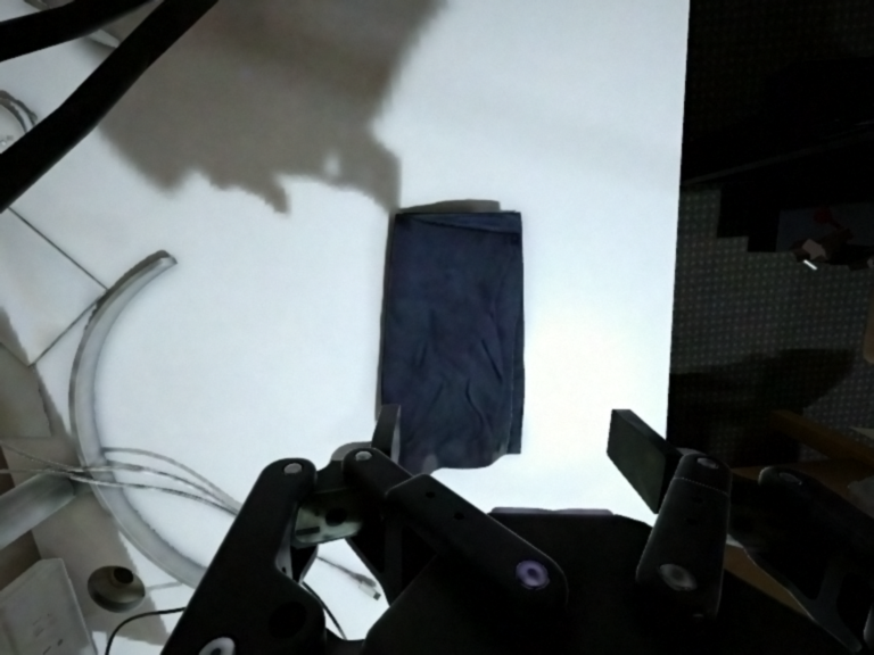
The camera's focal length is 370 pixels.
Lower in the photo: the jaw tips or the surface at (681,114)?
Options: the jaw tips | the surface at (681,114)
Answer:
the jaw tips
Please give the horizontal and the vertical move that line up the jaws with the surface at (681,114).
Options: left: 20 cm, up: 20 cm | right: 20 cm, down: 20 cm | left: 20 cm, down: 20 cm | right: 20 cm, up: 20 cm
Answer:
right: 20 cm, up: 20 cm
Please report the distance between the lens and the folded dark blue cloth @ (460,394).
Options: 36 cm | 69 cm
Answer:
36 cm
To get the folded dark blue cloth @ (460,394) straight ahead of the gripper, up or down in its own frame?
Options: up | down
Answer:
down
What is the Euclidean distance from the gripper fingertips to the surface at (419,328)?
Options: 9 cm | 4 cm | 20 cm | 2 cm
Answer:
20 cm
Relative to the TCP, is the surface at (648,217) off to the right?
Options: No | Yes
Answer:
Yes
